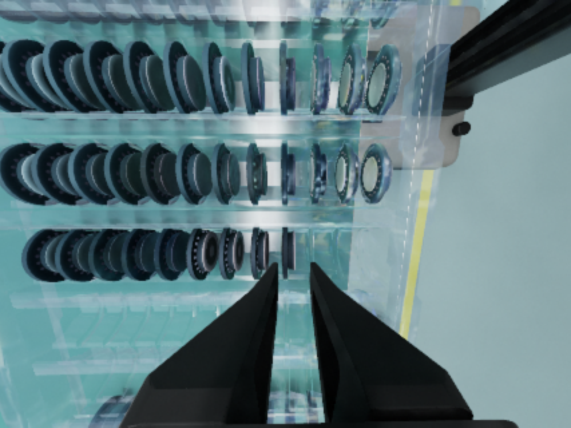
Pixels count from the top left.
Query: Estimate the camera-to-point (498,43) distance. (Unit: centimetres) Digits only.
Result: 36.0
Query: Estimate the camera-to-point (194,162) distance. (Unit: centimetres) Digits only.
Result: 12.1
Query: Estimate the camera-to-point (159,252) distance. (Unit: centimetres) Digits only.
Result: 12.7
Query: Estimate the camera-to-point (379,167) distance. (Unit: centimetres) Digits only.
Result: 11.8
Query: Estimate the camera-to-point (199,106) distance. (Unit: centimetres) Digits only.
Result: 12.7
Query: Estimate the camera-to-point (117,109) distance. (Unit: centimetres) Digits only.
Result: 12.1
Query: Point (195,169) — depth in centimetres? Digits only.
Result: 12.1
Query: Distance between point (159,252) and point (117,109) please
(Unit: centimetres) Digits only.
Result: 8.8
